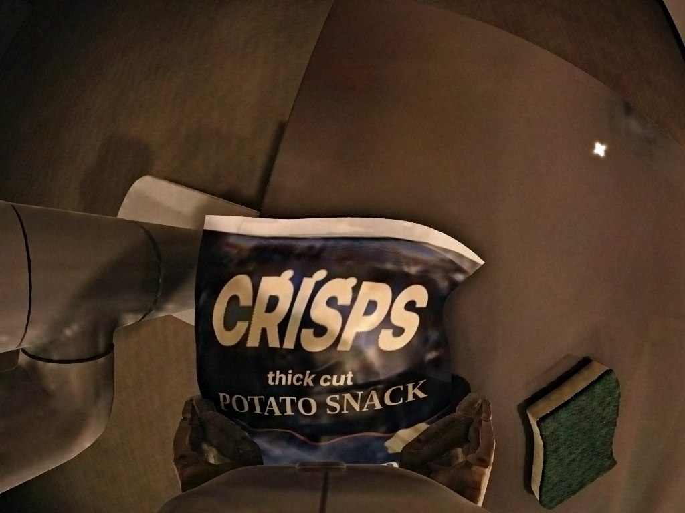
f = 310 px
From the camera, how far is the point at <216, 329> (metres)? Digits only.

0.139

What depth would a depth sensor at the camera report for the point at <397, 328> (metres)? Digits only.

0.143

Give me the direct distance from the point at <79, 413> to the point at <216, 329>. [metres] Digits only.

0.266

Tell me the distance between the camera and the point at <425, 331>. [metres] Digits only.

0.148

Camera-to-point at <99, 342> range (metres)? Digits only.

0.254

closer one? the point at <79, 413> / the point at <241, 393>

point at <241, 393>

